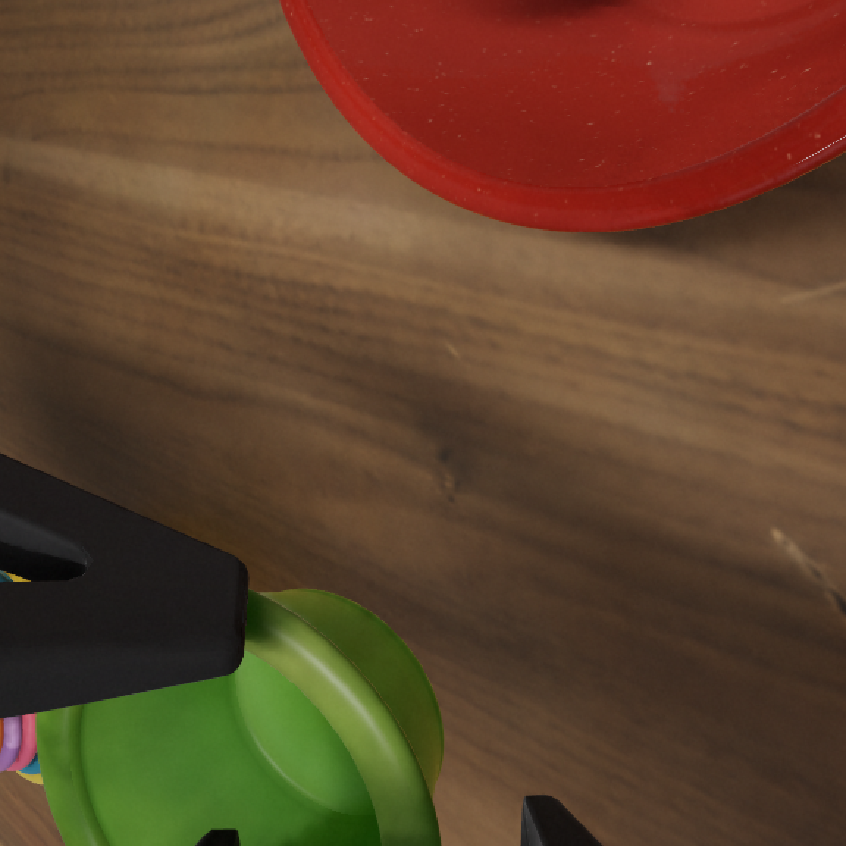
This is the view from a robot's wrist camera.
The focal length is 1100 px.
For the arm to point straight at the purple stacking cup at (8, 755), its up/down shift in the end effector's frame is 15 cm down.
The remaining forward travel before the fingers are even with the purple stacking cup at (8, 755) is 21 cm.
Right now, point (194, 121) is 27 cm from the gripper tips.
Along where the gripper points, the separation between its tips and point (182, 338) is 26 cm.
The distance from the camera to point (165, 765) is 14 cm.
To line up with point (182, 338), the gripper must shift left.
